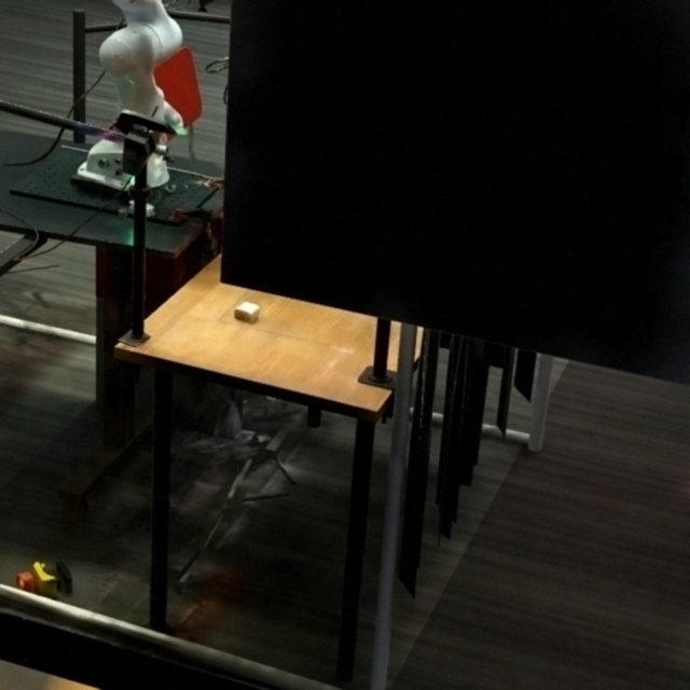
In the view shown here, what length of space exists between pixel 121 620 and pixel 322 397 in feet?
2.927

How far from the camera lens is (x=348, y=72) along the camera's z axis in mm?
3002

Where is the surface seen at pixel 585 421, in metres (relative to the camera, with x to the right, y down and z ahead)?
(0.709, 0.224, 5.059)

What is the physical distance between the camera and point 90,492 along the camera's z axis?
14.396 ft

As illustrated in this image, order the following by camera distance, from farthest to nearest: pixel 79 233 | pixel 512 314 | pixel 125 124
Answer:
1. pixel 79 233
2. pixel 125 124
3. pixel 512 314

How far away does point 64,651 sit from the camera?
3822mm

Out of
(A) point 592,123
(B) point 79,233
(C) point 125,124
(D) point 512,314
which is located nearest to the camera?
(A) point 592,123

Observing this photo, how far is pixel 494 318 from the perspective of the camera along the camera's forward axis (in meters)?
3.105

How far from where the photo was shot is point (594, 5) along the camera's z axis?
280.3cm

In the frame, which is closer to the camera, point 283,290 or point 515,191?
point 515,191

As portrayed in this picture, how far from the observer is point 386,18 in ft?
9.633

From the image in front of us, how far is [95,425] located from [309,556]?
33.58 inches

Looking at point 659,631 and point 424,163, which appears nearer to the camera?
point 424,163

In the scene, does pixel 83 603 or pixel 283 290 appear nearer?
pixel 283 290

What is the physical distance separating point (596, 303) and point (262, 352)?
922mm

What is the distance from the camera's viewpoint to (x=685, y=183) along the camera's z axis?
2876mm

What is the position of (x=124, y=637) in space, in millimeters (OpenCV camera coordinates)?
(-510, 677, 3978)

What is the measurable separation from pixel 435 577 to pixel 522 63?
69.53 inches

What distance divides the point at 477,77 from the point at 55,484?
2.085 m

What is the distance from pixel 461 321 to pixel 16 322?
250.6 centimetres

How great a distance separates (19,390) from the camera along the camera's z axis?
4992 mm

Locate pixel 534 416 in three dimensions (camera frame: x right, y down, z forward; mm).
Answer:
(533, 202, 4842)

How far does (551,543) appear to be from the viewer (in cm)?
447.0
